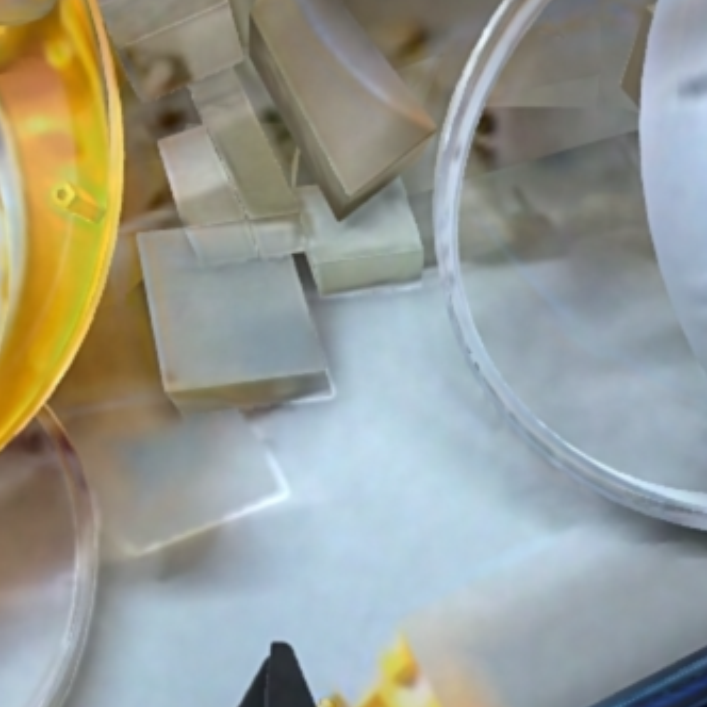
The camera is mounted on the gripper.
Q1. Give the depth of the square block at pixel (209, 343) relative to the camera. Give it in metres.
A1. 0.222

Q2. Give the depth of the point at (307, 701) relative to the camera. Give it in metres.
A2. 0.079

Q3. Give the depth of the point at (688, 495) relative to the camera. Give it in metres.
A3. 0.190

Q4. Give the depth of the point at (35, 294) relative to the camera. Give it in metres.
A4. 0.180

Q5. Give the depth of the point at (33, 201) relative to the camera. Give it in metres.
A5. 0.181

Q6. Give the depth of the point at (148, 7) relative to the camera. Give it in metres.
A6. 0.215

